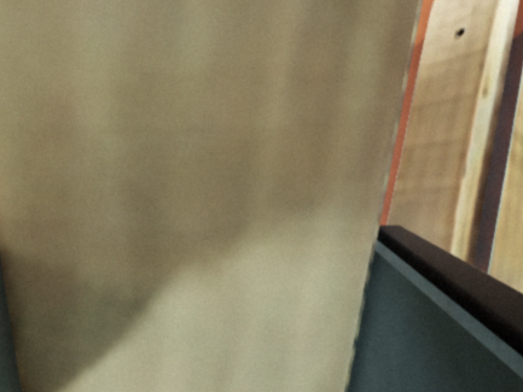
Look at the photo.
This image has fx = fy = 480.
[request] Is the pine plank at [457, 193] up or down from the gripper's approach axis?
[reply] Down
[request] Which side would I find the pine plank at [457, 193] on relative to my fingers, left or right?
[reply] Right
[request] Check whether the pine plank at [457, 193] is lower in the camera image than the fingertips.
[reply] No
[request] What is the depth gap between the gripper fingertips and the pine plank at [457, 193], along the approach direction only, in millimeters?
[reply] 162 millimeters
